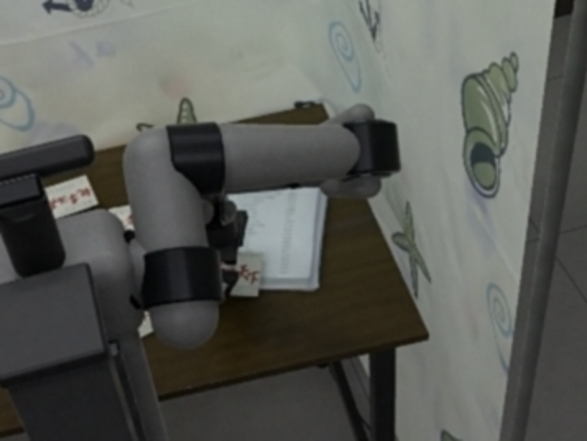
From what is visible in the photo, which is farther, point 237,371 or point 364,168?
point 237,371

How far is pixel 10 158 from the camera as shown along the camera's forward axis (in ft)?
3.381

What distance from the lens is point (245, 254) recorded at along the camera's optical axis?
1.708 metres

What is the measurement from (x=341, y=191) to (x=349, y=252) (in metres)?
0.408

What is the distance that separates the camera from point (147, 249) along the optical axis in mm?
1154

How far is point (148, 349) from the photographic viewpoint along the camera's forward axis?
159.1cm

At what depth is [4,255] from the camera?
1.132 m

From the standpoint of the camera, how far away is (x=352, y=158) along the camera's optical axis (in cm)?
124.7

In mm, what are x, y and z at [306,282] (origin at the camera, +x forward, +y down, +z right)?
(1663, 100, 21)

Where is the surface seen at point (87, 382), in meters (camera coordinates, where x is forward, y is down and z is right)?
(1.004, 0.160, -0.203)

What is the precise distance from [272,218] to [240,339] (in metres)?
0.268

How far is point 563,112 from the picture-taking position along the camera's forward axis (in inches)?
43.70

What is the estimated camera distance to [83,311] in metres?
1.012

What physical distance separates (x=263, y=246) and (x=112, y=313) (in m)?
0.599

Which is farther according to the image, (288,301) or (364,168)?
(288,301)

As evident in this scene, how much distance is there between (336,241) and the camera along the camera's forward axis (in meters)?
1.732

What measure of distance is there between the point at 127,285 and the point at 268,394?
1329 mm

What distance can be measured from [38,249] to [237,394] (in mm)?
1409

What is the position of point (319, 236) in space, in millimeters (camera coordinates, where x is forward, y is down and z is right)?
(1732, 26, 44)

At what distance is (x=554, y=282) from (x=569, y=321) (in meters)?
0.129
